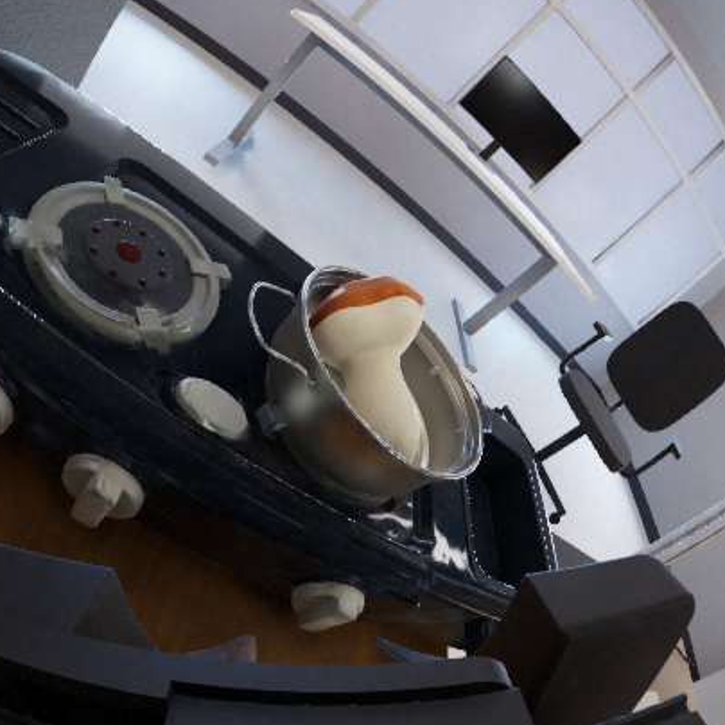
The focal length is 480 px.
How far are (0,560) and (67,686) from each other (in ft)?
0.065

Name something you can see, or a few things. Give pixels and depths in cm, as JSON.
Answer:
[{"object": "silver metal pot", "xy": [453, 402], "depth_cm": 21.8}]

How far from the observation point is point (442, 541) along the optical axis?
19.6cm

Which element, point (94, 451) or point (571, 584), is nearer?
point (571, 584)

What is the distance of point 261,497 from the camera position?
14.7 centimetres

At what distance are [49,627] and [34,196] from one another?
16.3 cm

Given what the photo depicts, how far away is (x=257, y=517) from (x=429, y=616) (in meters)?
0.101

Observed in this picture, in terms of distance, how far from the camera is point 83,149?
0.569ft

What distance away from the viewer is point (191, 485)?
0.452 ft

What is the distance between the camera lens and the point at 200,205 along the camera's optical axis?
0.216m

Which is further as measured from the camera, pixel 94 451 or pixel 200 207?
pixel 200 207

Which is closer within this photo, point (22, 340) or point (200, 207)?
point (22, 340)

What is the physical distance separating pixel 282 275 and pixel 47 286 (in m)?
0.126

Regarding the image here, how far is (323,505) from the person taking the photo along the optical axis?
0.531 ft

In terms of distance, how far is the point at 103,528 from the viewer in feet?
0.465

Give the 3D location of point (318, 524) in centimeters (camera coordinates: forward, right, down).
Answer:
(15.6, -1.4, 5.5)

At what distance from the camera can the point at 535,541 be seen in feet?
0.864

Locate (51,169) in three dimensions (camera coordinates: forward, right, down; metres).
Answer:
(0.152, -0.124, -0.076)
